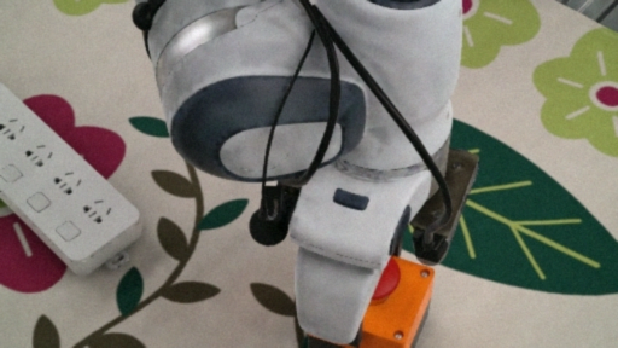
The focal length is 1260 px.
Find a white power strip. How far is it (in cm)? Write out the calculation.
Pixel: (45, 177)
Opposite edges: (19, 216), (79, 156)
Apparent span = √((79 − 19)² + (216 − 156)²) = 85 px
True span ≈ 7.4 cm
Depth = focal length × true span / apparent span = 1260 × 7.4 / 85 = 109.7 cm
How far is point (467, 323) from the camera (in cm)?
100.6
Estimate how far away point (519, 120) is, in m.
1.139
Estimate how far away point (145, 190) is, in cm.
109.9
